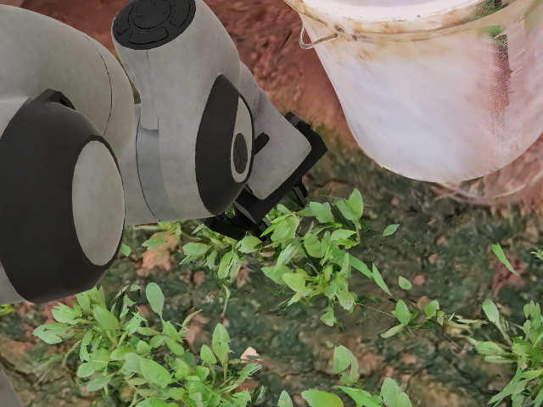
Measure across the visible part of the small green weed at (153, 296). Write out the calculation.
Physical span: about 2.4 cm
Endpoints: (153, 282), (153, 306)
Span in the image = 306 - 282 = 24 px
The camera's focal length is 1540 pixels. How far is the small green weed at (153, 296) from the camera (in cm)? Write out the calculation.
Depth = focal length * physical span / span in the image = 1540 * 2.4 / 24 = 154.0 cm
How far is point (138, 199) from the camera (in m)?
1.194
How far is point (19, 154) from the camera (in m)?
0.788
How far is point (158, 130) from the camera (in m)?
1.185
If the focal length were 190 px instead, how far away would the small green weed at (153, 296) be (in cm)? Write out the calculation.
Depth = focal length * physical span / span in the image = 190 * 2.4 / 24 = 19.0 cm
